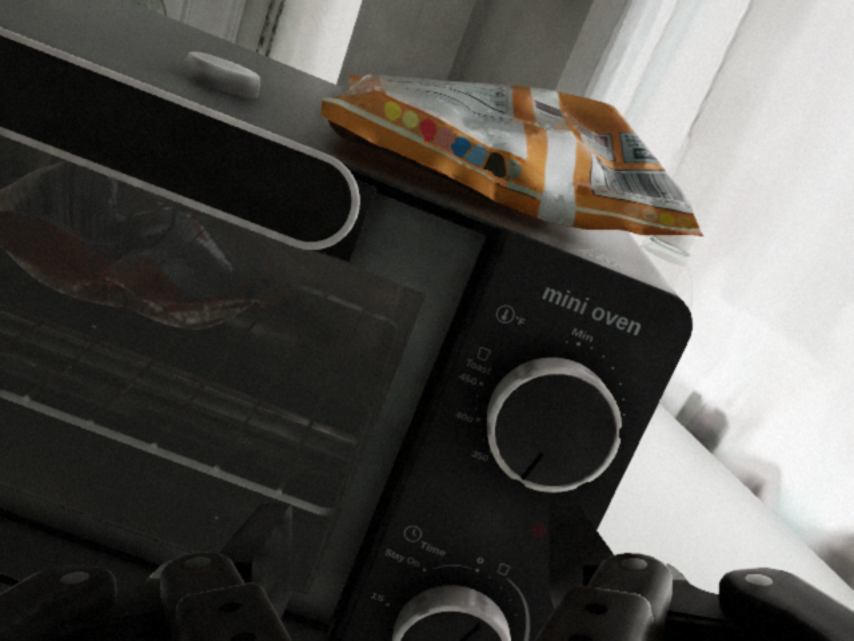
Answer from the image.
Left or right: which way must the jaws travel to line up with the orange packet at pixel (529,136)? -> Right.
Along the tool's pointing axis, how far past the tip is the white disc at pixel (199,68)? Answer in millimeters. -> 95 millimeters.
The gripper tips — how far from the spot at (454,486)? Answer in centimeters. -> 7.9 centimeters.
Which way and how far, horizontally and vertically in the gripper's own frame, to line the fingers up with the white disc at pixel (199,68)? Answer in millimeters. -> Left by 79 millimeters, up by 136 millimeters.
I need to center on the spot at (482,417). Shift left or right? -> Right.
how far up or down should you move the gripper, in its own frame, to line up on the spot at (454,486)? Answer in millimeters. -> Down by 10 millimeters.
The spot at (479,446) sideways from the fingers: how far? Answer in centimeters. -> Right by 2.0 centimeters.
